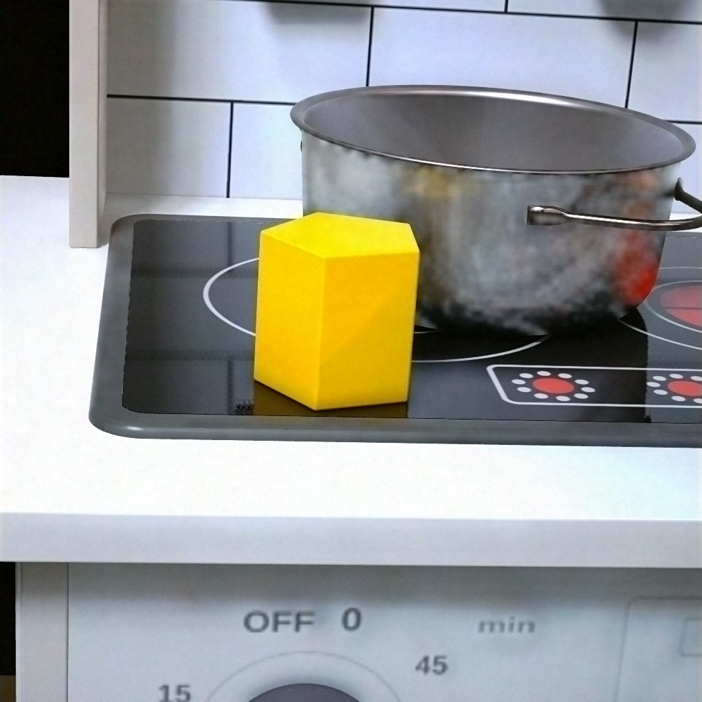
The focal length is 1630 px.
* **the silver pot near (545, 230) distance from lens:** 0.443 m.
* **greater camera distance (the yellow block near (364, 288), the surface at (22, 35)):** The surface at (22, 35).
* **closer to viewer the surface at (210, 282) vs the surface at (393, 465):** The surface at (393, 465).
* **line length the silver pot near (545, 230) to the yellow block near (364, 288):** 0.072 m.
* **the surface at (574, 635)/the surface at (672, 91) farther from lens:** The surface at (672, 91).
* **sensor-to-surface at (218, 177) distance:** 0.602 m.
